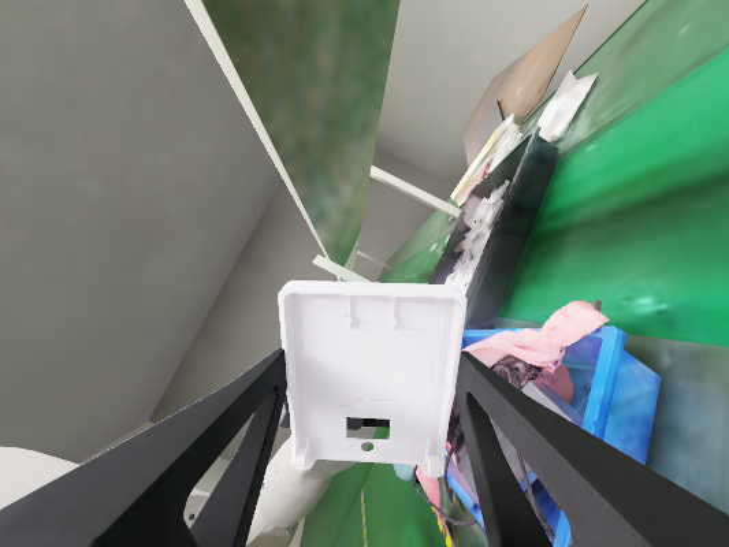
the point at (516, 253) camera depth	585 mm
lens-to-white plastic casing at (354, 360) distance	118 mm
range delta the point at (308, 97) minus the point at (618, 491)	279 mm
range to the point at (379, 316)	111 mm
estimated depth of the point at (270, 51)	225 mm
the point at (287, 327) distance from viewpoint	108 mm
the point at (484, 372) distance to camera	87 mm
